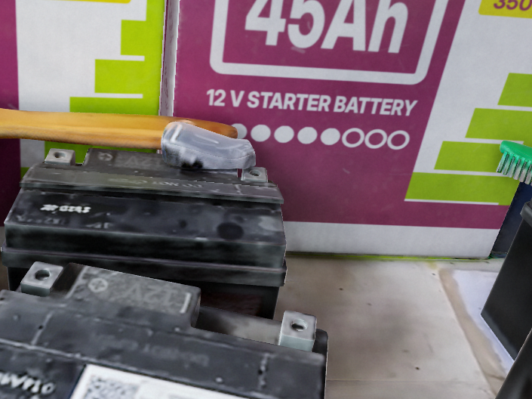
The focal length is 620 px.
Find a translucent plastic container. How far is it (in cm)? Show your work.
Location: (192, 144)
Opposite edges: (160, 141), (254, 154)
Size in the image = √((254 - 160)² + (154 - 141)²) = 95 px
True size ≈ 4.5 cm
Distance = focal length · true size / size in the image = 620 · 4.5 / 95 = 29.4 cm
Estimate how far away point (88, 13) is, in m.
0.288
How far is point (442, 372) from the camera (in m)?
0.309
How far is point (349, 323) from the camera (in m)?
0.332
